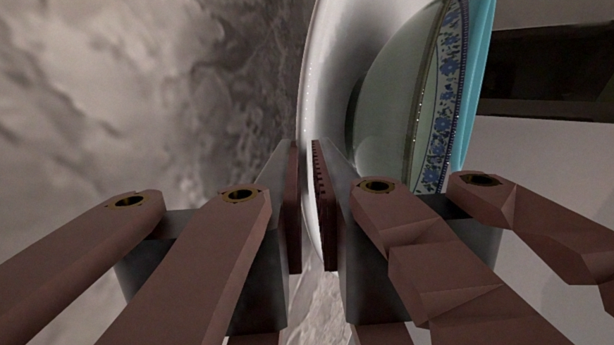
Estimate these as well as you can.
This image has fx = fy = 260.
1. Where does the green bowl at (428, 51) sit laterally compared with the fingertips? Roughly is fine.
Something like 5 cm right.
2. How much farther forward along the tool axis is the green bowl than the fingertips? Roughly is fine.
About 1 cm along the axis.
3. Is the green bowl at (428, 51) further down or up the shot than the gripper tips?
In the shot, the green bowl at (428, 51) appears further up.
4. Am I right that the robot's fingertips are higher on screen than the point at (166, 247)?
Yes.
